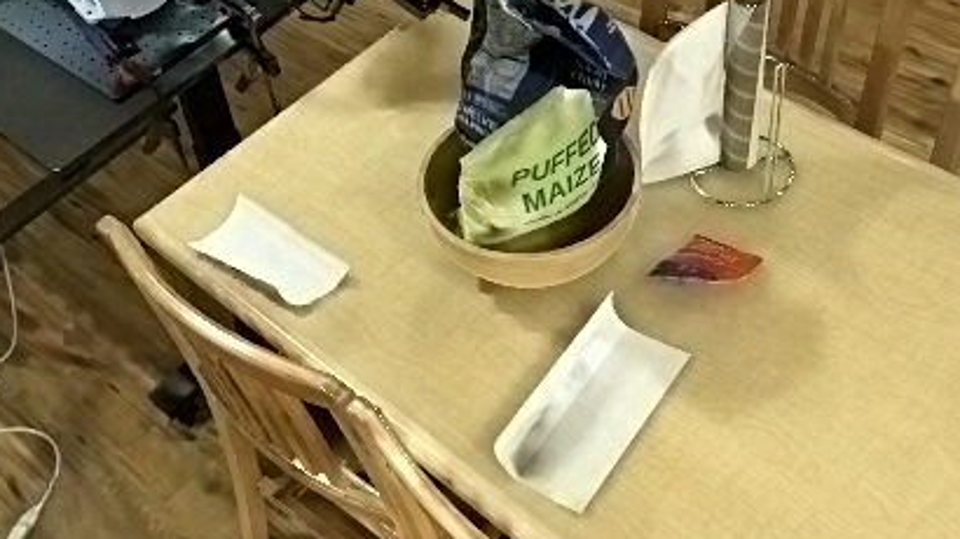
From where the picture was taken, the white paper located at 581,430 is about 5 feet away.
